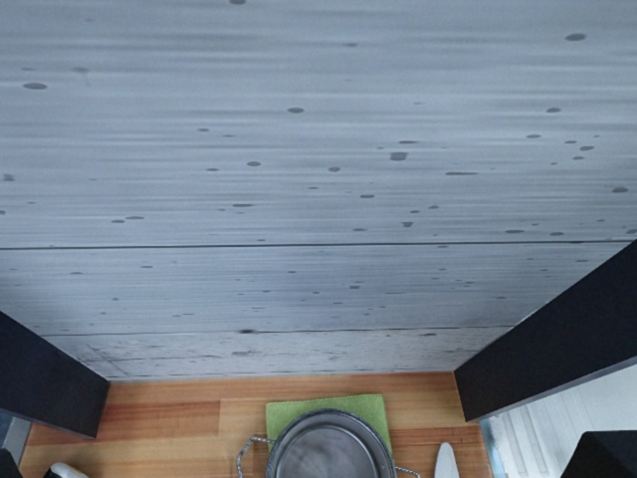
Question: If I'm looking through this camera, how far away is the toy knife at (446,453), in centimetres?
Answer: Around 33.4 cm.

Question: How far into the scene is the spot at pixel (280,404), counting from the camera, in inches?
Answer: Around 13.5 in.

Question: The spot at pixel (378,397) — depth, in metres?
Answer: Around 0.353 m.

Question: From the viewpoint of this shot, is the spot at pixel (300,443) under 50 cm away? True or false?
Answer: True.

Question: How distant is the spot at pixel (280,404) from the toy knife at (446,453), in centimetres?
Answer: Around 14.7 cm.

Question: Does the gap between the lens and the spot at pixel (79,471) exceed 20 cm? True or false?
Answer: True.

